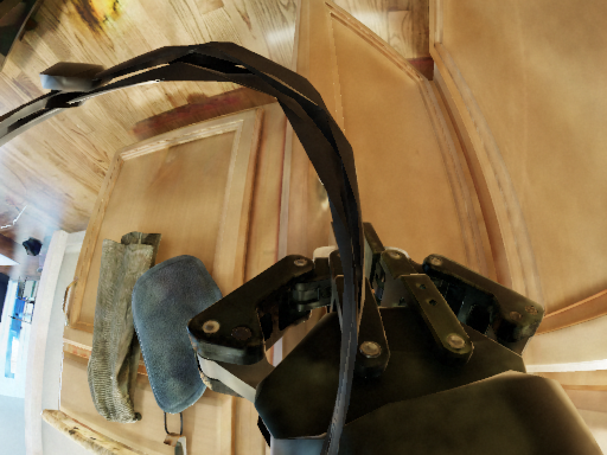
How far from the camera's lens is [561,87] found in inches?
5.91

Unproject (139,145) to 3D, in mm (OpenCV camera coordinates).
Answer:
(-449, -225, 705)

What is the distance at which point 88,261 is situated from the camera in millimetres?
580

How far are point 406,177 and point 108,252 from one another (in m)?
0.511

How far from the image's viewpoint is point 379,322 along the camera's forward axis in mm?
79

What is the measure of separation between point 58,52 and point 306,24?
76.5cm

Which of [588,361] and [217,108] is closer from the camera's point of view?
[588,361]

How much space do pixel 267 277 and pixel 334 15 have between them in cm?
45.6

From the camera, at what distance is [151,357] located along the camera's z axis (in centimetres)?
37.3

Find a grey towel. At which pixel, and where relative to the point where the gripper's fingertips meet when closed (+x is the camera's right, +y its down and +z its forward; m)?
[113,363], offset (-0.342, 0.219, 0.216)

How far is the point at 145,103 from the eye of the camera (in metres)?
0.756

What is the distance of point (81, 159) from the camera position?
0.963m

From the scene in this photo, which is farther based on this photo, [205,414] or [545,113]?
[205,414]

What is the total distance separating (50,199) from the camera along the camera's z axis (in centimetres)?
123.8

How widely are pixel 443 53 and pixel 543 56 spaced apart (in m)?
0.291

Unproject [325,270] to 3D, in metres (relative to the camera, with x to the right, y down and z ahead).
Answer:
(0.009, 0.018, 0.123)

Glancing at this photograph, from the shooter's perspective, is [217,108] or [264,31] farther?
[217,108]

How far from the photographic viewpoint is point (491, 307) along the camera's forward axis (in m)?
0.096
